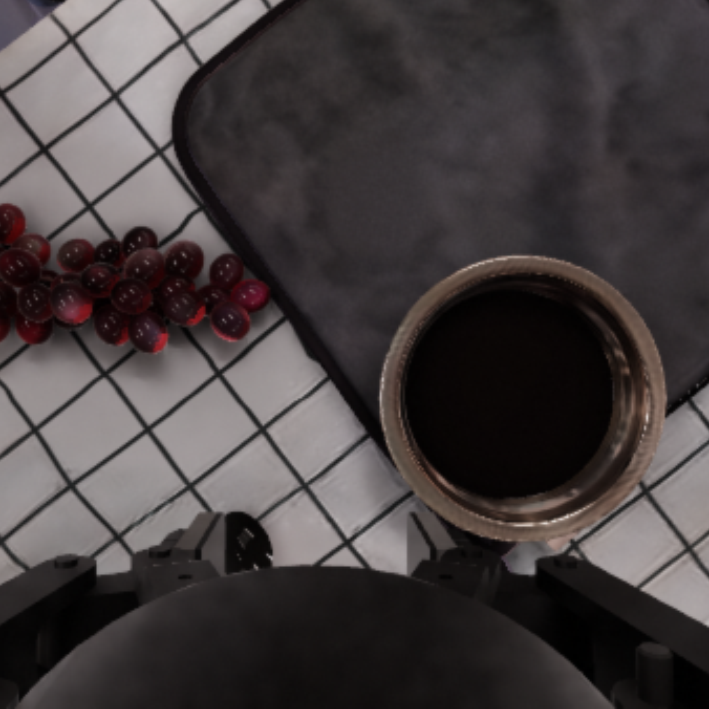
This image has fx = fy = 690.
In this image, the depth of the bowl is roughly 14 inches.
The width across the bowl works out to 5 inches.
